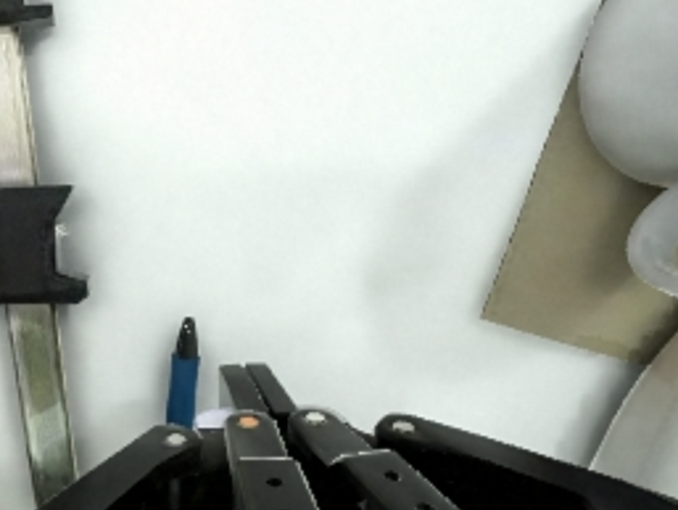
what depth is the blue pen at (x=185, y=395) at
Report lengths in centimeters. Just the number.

19.0

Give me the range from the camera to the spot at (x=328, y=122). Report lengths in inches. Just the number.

8.2

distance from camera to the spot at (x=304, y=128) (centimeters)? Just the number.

20.4

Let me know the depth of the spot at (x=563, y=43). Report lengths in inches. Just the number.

9.4

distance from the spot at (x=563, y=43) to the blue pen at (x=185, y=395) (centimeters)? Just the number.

19.1

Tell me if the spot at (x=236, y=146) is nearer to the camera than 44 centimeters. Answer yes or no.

yes

